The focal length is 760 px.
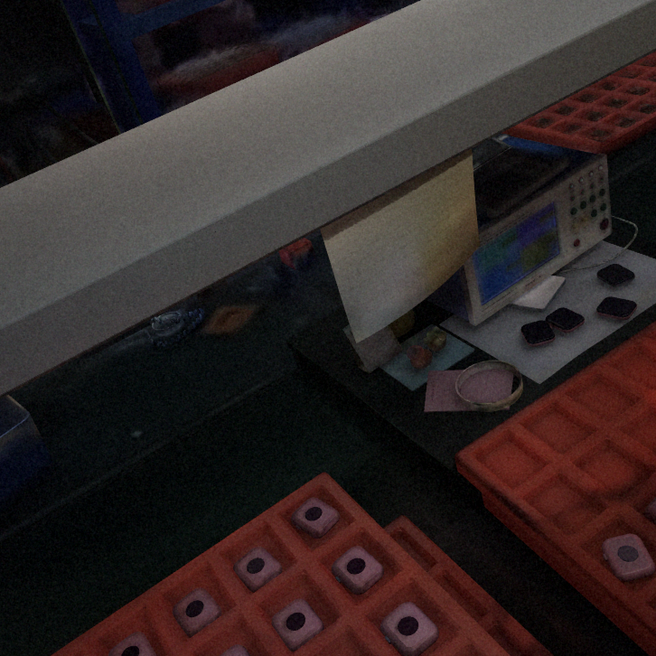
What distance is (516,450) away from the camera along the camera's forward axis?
85.1cm

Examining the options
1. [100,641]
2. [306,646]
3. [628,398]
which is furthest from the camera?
[628,398]

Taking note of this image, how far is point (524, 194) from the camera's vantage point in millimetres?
1027

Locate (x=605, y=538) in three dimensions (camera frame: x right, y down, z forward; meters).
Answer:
(0.272, 0.206, 0.738)

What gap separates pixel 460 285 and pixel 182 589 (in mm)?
532

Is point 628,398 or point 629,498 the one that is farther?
point 628,398

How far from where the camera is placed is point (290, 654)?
649mm

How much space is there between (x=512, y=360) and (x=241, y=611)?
493mm

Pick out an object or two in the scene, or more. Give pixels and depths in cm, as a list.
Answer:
- beige ring [487,363]: 98.8 cm
- rounded square block [407,625]: 64.2 cm

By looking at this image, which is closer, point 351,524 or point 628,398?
point 351,524

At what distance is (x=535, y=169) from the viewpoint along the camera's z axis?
3.481 ft

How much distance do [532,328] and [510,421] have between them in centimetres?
19.5

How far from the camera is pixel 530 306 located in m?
1.067

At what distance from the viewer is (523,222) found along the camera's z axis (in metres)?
1.028

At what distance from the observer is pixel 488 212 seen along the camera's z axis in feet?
3.313

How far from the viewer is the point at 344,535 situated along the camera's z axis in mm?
738

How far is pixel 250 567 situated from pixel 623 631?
357 mm

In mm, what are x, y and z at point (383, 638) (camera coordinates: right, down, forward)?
(47, 263, 640)
